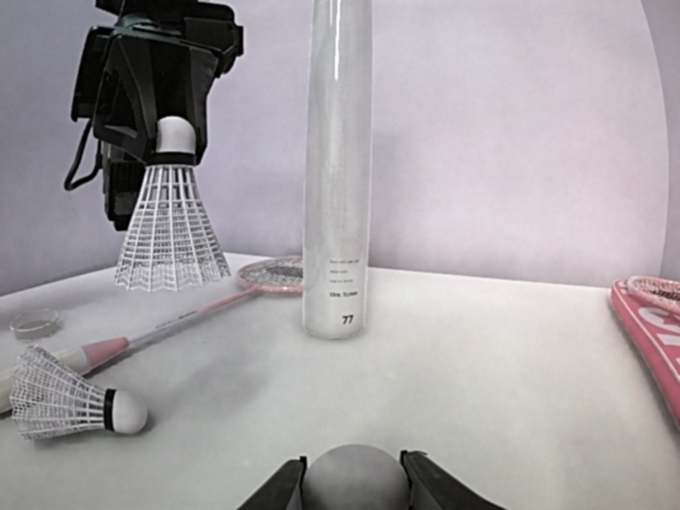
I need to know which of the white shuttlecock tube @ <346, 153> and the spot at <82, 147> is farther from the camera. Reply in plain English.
Comparing how far the white shuttlecock tube @ <346, 153> and the spot at <82, 147> are from the camera, the farther is the white shuttlecock tube @ <346, 153>.
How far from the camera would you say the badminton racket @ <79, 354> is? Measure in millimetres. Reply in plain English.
The range from the camera to the badminton racket @ <79, 354> is 177 millimetres.
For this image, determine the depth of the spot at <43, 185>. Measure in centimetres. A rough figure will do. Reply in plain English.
The z-distance from the camera to the spot at <43, 185> is 37 centimetres.
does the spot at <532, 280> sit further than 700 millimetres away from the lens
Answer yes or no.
No
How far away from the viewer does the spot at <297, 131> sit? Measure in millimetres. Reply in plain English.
Along the camera's viewing axis, the spot at <297, 131> is 635 millimetres out.
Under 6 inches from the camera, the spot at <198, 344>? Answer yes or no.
No
